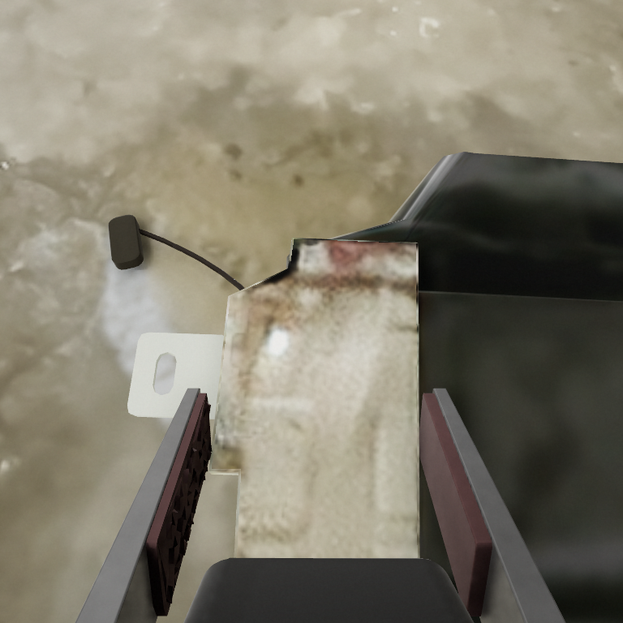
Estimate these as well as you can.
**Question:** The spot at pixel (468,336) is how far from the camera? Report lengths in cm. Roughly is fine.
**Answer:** Approximately 17 cm.

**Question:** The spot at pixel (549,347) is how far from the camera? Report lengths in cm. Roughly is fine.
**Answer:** Approximately 17 cm.

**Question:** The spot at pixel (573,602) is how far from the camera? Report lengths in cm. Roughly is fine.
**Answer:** Approximately 15 cm.

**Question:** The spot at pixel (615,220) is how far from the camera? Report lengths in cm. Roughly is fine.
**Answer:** Approximately 20 cm.

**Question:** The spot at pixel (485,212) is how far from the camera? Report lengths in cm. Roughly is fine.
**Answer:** Approximately 20 cm.

